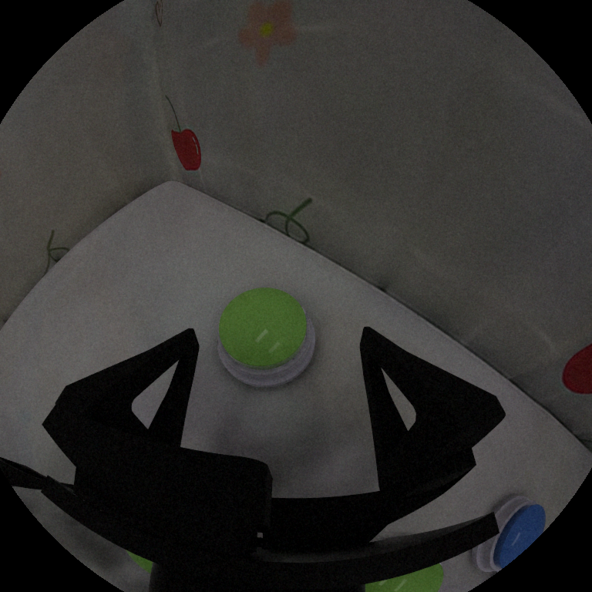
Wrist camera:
Can I get the width of the green button at (280, 347)?
A. 1.8 centimeters B. 8.2 centimeters C. 3.8 centimeters D. 0.8 centimeters
=> B. 8.2 centimeters
